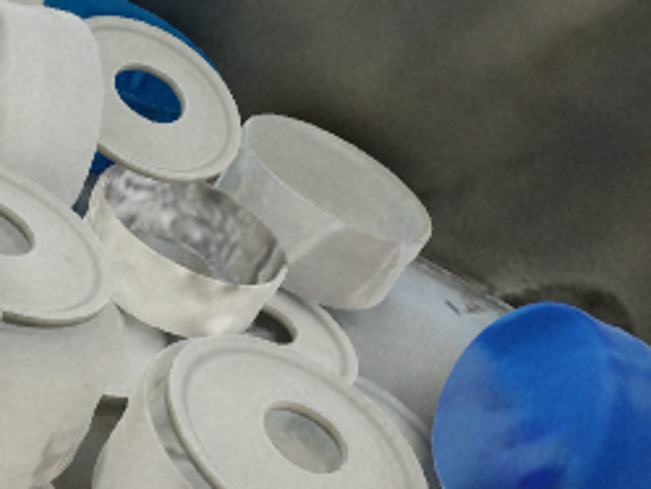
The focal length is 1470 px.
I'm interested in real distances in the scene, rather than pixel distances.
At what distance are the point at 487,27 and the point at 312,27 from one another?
51mm

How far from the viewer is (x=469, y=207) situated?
0.46 meters

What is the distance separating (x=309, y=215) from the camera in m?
0.39

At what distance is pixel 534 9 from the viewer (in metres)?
0.42

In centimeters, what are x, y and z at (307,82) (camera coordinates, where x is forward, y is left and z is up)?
(44.3, 0.6, 4.9)

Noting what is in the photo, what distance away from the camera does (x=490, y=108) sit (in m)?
0.44

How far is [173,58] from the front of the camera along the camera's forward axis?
15.68 inches

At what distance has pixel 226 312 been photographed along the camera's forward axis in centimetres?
34.9

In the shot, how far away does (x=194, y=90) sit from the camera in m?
0.39

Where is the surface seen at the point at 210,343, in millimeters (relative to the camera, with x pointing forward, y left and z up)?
(300, 23, -20)

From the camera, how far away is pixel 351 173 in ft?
1.45

